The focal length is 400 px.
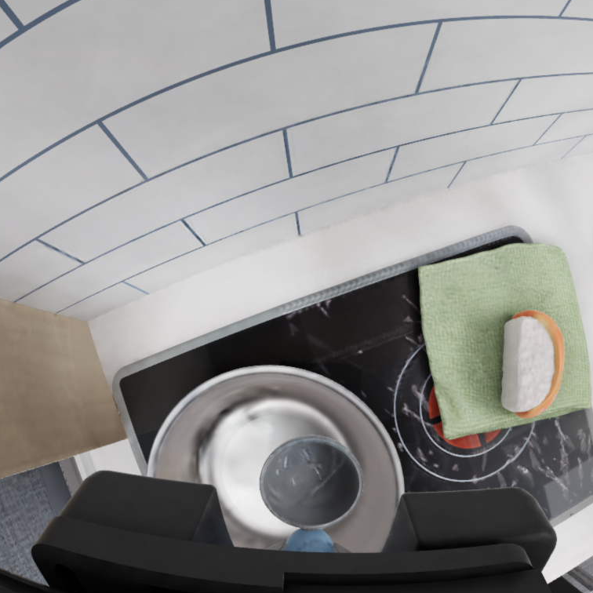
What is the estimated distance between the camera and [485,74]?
0.12 meters

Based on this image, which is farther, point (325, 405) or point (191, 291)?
point (191, 291)

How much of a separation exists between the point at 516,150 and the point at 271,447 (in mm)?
225

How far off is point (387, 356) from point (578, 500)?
164 mm

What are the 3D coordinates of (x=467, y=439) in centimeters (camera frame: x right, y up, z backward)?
(9.8, -8.1, -20.6)

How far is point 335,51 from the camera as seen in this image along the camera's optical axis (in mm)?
100

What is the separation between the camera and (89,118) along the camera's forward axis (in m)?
0.09

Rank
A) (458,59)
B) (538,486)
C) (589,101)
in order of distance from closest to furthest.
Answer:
(458,59)
(589,101)
(538,486)

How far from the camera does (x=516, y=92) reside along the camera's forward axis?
5.56 inches

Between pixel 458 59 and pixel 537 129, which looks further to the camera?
pixel 537 129

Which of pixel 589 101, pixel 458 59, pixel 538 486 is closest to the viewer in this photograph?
pixel 458 59

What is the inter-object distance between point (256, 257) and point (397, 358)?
10.0 centimetres

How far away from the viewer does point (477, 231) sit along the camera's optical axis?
0.765ft

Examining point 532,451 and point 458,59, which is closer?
point 458,59

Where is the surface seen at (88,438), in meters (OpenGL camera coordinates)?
(-0.110, -0.071, -0.183)

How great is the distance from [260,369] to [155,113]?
11.3 cm

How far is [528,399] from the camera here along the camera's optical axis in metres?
0.18

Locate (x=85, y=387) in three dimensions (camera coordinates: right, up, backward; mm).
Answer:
(-120, -48, -202)

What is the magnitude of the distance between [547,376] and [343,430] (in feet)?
0.37

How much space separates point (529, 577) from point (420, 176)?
0.21 meters

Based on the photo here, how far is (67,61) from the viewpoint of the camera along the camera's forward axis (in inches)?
2.77

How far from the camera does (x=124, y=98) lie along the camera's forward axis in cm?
9.0

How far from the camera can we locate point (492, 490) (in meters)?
0.05
